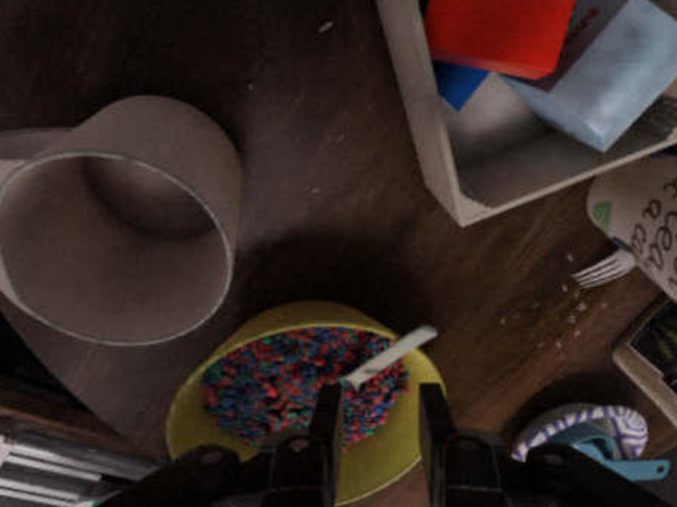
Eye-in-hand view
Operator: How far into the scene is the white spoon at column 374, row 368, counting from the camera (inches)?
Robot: 10.8 inches.
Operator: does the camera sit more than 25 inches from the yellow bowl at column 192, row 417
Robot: No.
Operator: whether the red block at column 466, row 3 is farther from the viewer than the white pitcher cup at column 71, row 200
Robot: No.
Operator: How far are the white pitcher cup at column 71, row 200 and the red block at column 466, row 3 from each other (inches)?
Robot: 7.8 inches.
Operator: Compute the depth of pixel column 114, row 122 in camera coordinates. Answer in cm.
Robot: 18.2 centimeters.
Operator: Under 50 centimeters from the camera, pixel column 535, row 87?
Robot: Yes.
